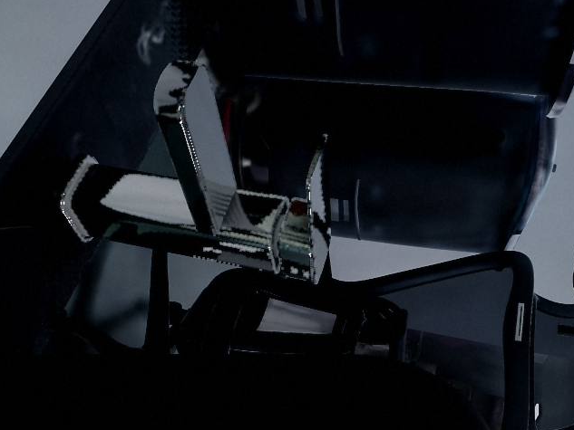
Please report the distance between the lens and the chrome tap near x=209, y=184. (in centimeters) In this image, the depth of the chrome tap near x=209, y=184 is roughly 35.6 centimeters.
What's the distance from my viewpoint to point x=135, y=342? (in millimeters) The camera is separated from point x=135, y=342 by 1774 millimeters.
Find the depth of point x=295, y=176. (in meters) Point x=295, y=176 is at a depth of 2.066 meters.
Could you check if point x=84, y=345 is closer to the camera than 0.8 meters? No
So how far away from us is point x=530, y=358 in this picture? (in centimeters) The distance from the camera to point x=530, y=358 is 111.8 centimeters.
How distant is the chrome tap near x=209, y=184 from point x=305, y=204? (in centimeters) A string stretched from point x=305, y=204 to the chrome tap near x=209, y=184 would measure 6.6 centimeters.
